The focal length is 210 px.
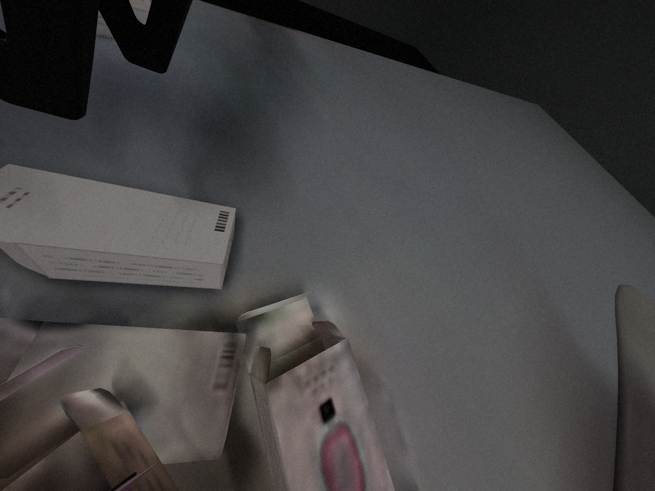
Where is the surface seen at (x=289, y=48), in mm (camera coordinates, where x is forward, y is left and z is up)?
(339, 63, 324)

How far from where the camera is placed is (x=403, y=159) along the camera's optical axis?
32.3 centimetres

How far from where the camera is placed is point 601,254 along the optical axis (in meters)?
0.50

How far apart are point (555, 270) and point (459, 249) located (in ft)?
0.80

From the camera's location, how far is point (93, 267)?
0.10 m

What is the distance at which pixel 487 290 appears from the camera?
10.22 inches

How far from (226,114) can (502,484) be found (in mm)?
405

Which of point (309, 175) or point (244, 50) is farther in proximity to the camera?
point (244, 50)

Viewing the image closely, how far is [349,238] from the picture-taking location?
0.21m

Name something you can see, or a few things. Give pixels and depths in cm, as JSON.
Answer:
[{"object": "white box", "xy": [169, 244], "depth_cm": 10.8}]

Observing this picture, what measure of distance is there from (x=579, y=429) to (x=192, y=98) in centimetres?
52.4

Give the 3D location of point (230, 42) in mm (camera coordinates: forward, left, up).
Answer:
(280, 131, 275)

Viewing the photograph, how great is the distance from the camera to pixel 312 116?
10.95 inches

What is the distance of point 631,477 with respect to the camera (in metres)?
0.20

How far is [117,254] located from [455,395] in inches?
9.99

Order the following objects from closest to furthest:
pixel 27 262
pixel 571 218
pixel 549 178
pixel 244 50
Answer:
pixel 27 262 < pixel 244 50 < pixel 571 218 < pixel 549 178

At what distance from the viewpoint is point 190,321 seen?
127 mm

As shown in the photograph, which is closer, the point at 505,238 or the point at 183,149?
the point at 183,149
